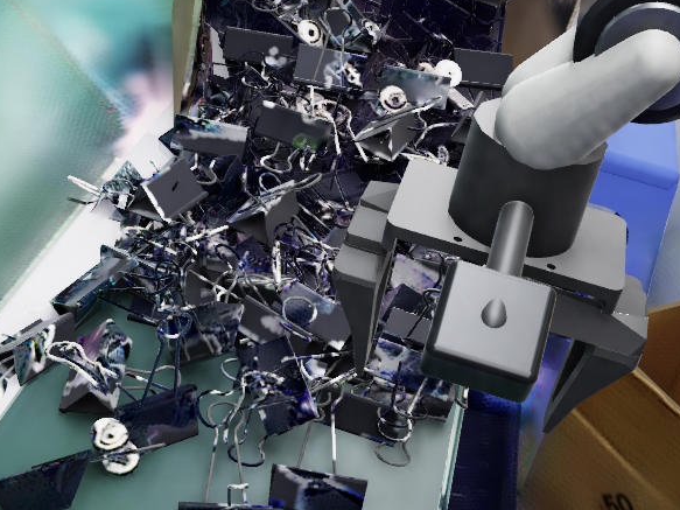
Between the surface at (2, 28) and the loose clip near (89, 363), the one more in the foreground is the loose clip near (89, 363).
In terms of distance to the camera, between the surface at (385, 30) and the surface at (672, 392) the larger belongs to the surface at (672, 392).
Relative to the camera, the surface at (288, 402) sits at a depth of six hundred seventy-six millimetres.
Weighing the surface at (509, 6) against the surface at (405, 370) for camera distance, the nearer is the surface at (405, 370).
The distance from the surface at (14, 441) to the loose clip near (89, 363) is fifty-nine millimetres.
